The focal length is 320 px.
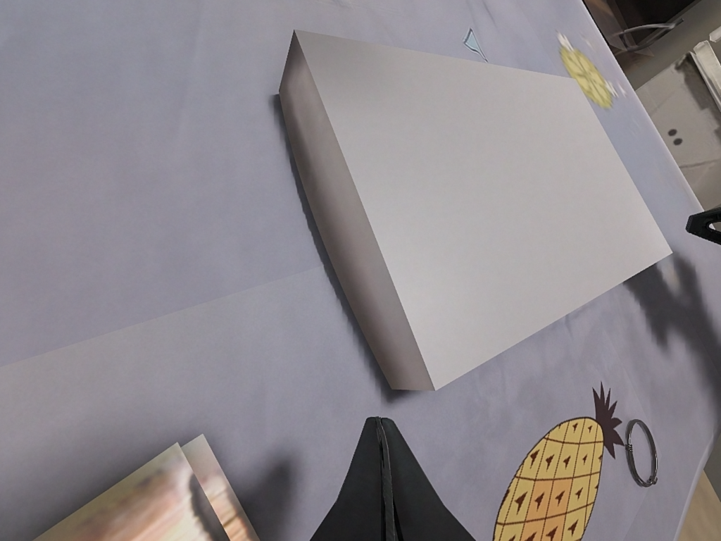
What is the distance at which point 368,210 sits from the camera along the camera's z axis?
0.15m

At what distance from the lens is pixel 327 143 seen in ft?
0.52

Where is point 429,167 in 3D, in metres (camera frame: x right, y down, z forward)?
(0.037, -0.056, 0.175)

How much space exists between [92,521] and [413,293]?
125 mm

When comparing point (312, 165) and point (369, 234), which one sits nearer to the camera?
point (369, 234)

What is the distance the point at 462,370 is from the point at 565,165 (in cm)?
19.6

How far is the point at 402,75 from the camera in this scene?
190 mm

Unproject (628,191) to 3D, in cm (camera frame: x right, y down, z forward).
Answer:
(23.3, -6.8, 28.1)

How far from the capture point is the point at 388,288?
143 millimetres

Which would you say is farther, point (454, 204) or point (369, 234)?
point (454, 204)

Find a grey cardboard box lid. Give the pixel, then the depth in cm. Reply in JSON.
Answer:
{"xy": [406, 202], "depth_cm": 15.9}

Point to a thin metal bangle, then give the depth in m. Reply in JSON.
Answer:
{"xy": [628, 449], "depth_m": 0.238}

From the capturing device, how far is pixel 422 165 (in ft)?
0.57

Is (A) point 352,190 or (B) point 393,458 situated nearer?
(B) point 393,458

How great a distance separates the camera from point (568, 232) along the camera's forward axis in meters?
0.22

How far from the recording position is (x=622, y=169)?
0.29 meters

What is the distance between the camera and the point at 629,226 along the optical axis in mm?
260

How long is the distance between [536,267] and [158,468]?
0.645 feet

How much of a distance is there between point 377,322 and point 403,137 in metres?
0.10
